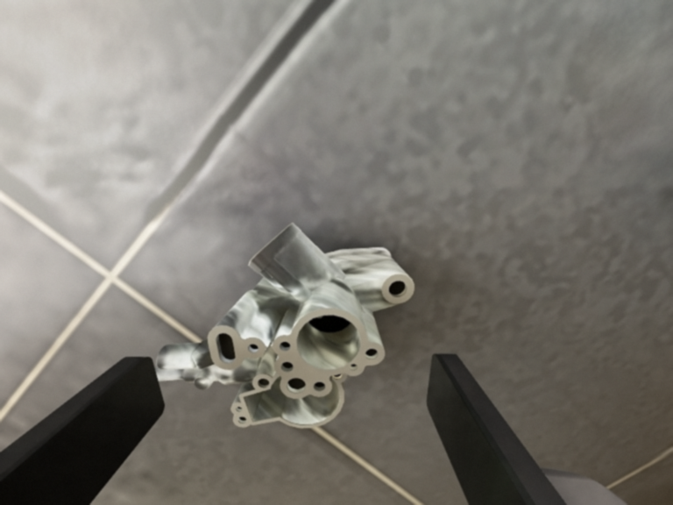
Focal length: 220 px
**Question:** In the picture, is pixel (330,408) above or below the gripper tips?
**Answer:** Below.

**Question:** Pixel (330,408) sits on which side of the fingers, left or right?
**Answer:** Right.

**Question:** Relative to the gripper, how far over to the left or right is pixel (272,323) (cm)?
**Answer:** 1.3 cm to the left.

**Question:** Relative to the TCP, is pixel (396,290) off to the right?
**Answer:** Yep.

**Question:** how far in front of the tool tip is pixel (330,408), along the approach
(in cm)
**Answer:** 2.1 cm.

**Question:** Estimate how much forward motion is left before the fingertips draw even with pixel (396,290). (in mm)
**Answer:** 29 mm.

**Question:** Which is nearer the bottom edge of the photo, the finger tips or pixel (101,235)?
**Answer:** The finger tips.

